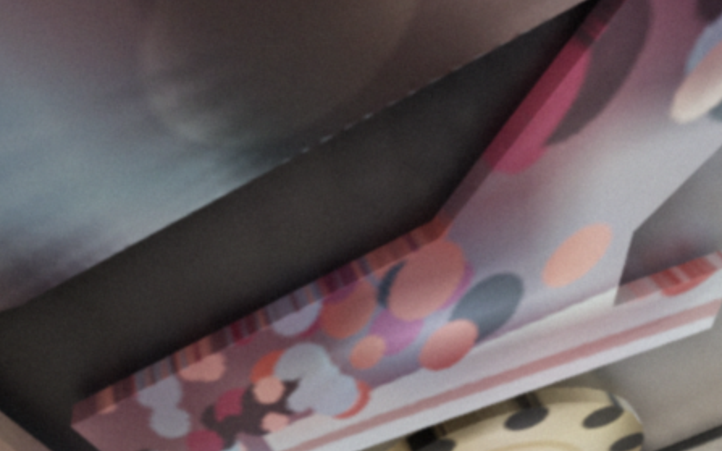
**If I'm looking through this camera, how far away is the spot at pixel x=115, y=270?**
3 in

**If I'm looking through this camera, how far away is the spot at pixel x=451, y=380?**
4 in

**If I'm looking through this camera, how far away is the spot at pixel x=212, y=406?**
3 in

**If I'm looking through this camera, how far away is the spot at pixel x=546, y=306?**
3 in

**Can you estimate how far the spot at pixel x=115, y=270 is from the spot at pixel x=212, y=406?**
1 in

